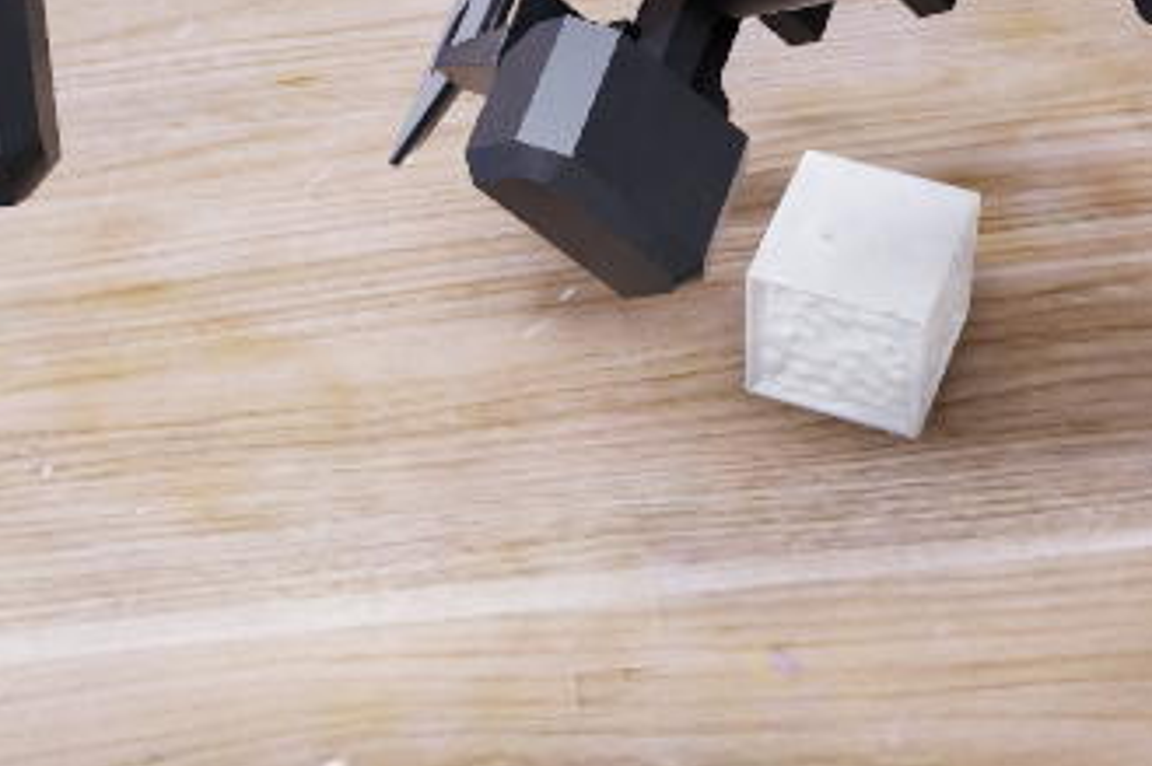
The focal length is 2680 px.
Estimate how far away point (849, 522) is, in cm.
76.5
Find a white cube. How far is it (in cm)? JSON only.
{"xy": [845, 344], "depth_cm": 77.0}
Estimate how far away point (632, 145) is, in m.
0.590
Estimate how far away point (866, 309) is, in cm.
75.2
